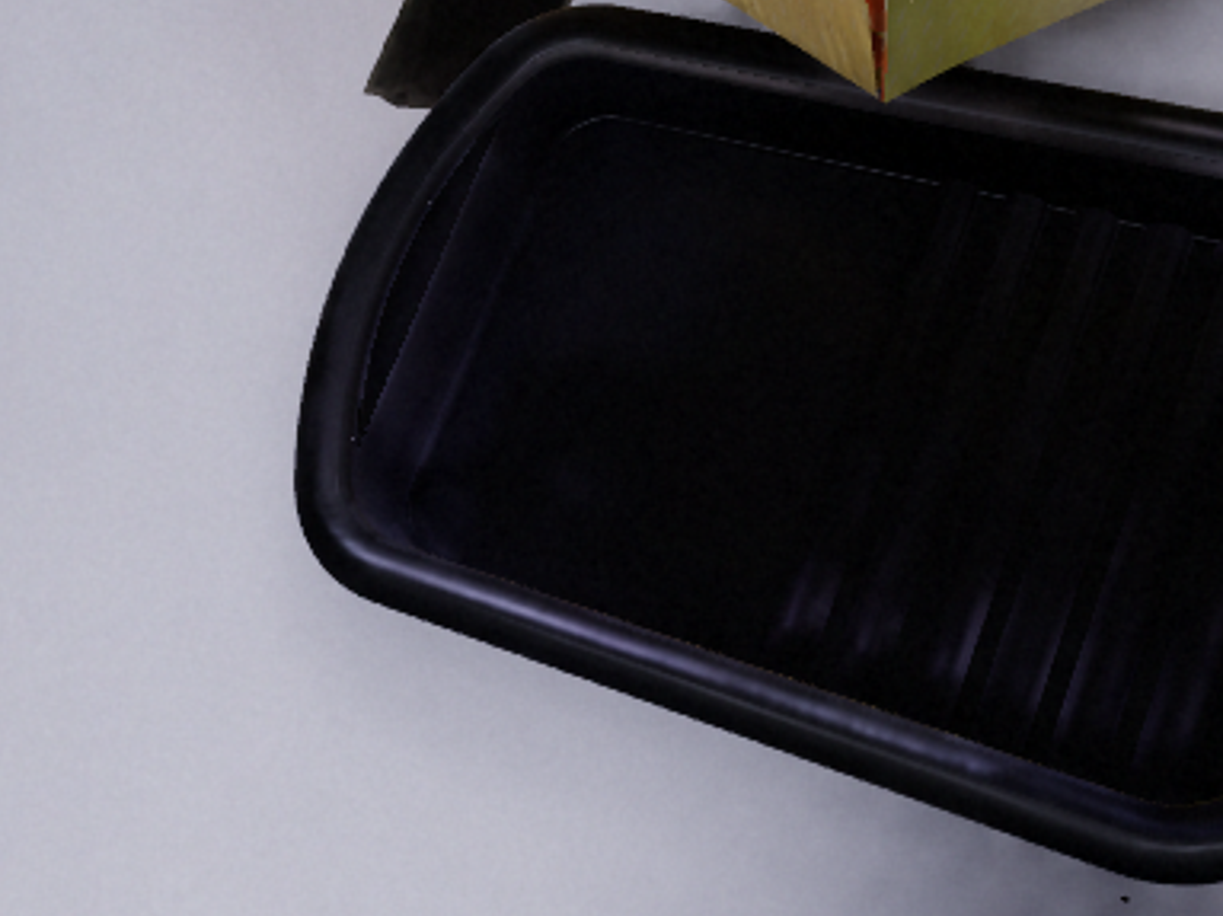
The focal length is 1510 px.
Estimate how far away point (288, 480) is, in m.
0.386
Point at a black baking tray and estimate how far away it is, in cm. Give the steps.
Position in the image: (959, 384)
Edges: (790, 752), (1035, 80)
Span in pixels = sqrt((1035 - 790)^2 + (752 - 80)^2) = 715 px
True span: about 15.1 cm
Distance from the camera = focal length * true span / span in pixels = 1510 * 15.1 / 715 = 31.9 cm
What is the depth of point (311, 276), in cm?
40.2
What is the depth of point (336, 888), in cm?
34.9
